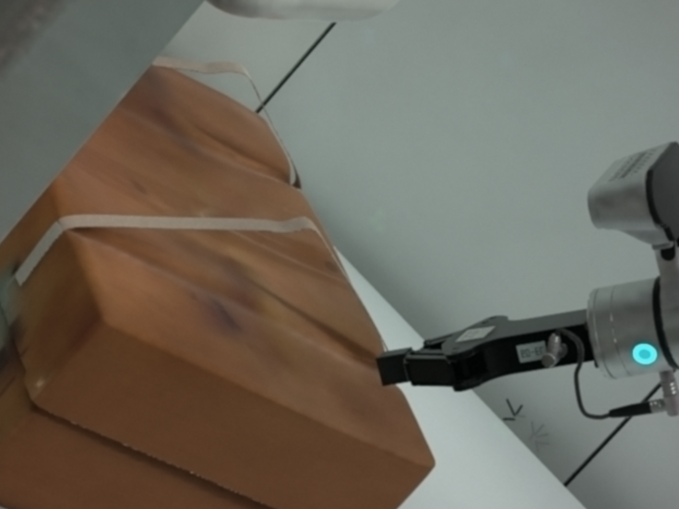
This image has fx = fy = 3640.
Q1. The point at (597,453) is further than the point at (244,288) by how much?
A1. 1.9 feet.

Q2. Give me the difference in range between the point at (201,230) and the point at (8,200), the first being farther.
A2. 1.8 feet.

Q3. depth from camera for the point at (394,491)
A3. 7.6 feet.

Q4. dist the point at (394,491) to the point at (597,453)?
A4. 2.0 feet.

